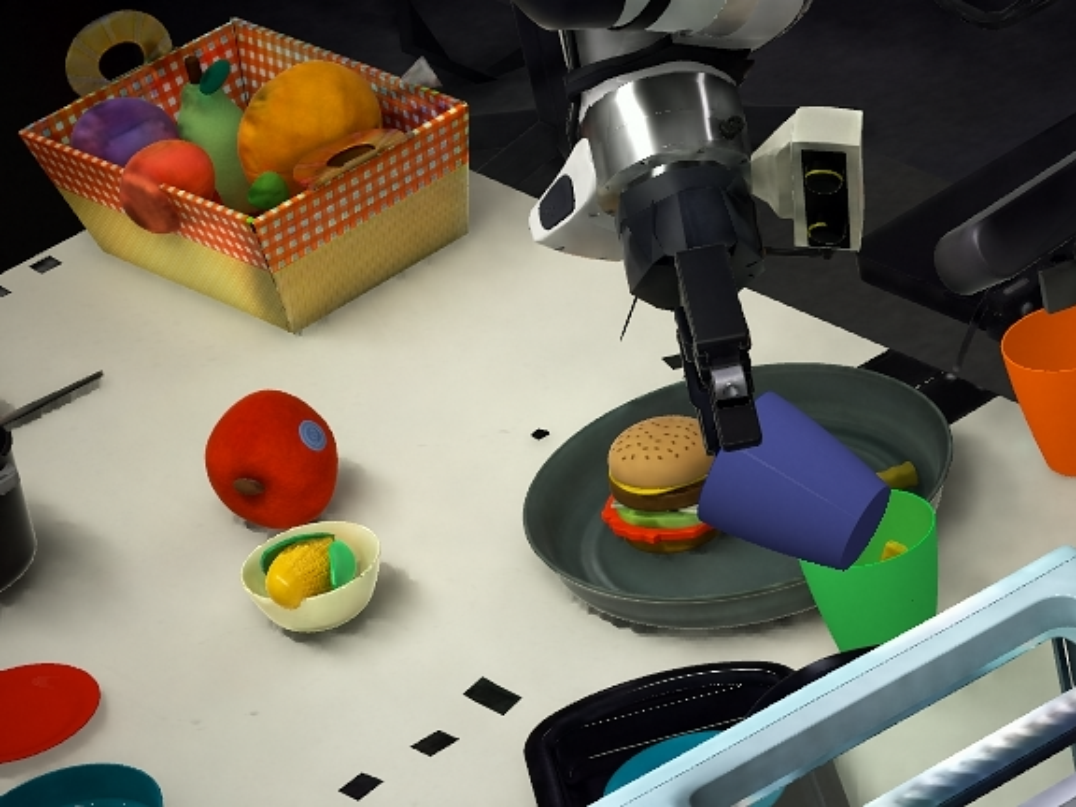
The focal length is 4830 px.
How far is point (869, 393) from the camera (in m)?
2.832
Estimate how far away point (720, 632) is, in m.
2.692
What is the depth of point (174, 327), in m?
3.132
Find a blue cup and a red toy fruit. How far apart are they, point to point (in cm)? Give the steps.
Blue cup: pixel (751, 490), depth ≈ 248.1 cm
Red toy fruit: pixel (262, 479), depth ≈ 285.0 cm
Gap in the image plane ≈ 28.6 cm
Depth gap = 285.0 - 248.1 = 36.9 cm
Straight-line distance = √(gap in the image plane² + depth gap²) = √(28.6² + 36.9²) = 46.7 cm
